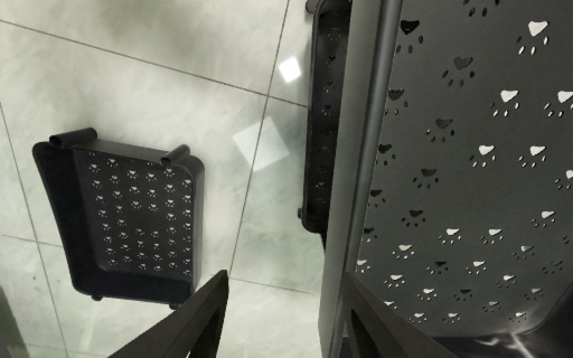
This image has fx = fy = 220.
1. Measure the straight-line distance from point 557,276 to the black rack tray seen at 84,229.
1.001 m.
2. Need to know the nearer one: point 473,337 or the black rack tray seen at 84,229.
Point 473,337.
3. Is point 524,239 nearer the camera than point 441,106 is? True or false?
False.
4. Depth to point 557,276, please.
0.279 m.
